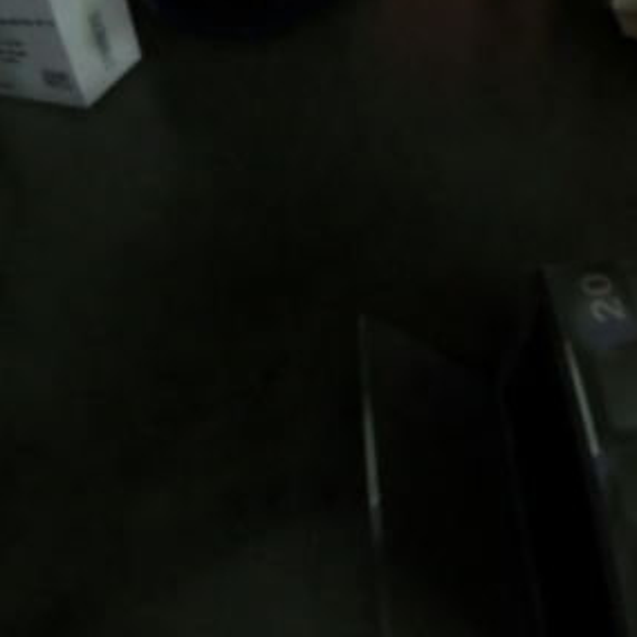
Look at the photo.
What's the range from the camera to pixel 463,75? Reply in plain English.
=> Pixel 463,75 has a depth from the camera of 383 mm.
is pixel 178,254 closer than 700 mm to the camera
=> Yes.
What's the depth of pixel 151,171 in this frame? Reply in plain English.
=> In this image, the depth of pixel 151,171 is roughly 351 mm.
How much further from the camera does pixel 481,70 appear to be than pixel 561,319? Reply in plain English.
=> Subtracting the depth of pixel 561,319 from that of pixel 481,70 gives 218 mm.
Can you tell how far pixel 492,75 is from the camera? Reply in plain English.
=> Seen from the camera, pixel 492,75 lies at a depth of 382 mm.
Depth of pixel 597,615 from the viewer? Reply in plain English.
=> Seen from the camera, pixel 597,615 lies at a depth of 182 mm.
